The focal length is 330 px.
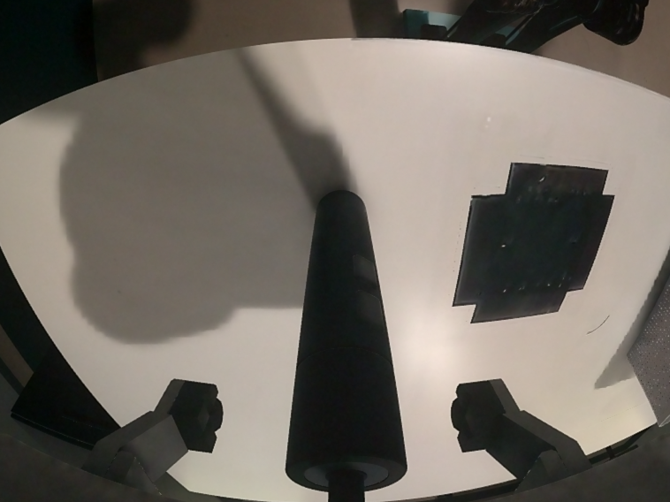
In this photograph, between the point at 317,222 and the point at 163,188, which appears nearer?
the point at 317,222

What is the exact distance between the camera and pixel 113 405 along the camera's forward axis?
38.3 centimetres

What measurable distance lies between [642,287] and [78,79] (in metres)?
1.453

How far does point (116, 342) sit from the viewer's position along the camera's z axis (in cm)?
30.4

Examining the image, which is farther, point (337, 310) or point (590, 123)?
point (590, 123)

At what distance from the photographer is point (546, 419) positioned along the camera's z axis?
1.347ft

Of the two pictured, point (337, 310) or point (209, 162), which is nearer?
point (337, 310)

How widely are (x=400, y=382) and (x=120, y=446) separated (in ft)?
1.005

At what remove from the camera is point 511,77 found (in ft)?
0.568

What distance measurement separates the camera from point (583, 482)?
4.4 cm

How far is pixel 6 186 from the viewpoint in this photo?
202mm

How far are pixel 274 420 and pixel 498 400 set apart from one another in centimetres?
35.5

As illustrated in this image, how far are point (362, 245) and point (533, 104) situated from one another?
156 mm

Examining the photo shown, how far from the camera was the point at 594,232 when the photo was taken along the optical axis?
23.3 cm

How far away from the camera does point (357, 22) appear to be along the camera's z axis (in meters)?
0.750

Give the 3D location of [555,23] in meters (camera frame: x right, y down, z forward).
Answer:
(0.401, -0.414, 0.407)

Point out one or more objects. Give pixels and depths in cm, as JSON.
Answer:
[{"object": "black cylinder", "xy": [358, 426], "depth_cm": 7.5}]

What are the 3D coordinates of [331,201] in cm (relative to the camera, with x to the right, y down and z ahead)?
(-0.2, -3.0, 20.1)
